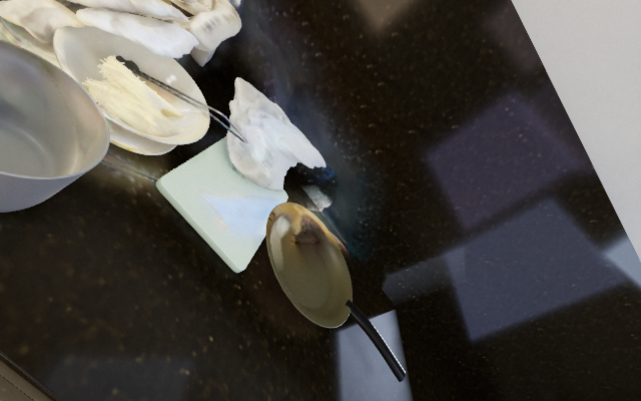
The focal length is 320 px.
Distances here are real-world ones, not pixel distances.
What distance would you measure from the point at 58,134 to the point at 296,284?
0.42m

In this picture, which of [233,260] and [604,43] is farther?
[604,43]

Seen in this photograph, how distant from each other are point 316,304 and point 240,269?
198 millimetres

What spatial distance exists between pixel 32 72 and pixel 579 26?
0.83 m

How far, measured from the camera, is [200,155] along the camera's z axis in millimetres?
545

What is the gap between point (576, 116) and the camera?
657mm

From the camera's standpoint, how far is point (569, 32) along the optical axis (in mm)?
600

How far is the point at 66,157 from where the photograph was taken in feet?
1.15

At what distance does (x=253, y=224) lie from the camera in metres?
0.57

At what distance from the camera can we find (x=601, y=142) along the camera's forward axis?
668mm

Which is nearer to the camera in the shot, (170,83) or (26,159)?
(26,159)

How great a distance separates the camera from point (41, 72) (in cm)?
31.7

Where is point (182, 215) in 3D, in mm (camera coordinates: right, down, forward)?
(-198, 21, 465)

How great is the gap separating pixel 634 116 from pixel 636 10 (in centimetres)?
19.3

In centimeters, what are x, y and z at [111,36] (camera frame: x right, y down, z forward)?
(-30.3, -23.8, 46.9)

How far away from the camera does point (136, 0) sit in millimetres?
390

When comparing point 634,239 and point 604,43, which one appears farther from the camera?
point 634,239

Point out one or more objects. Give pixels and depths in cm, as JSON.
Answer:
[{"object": "white plastic bag", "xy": [246, 110], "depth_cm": 62.4}, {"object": "dark utensil", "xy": [132, 64], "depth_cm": 50.0}, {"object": "frying pan", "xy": [303, 272], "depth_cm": 64.1}, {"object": "pale green cutting board", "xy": [197, 197], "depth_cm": 49.1}]
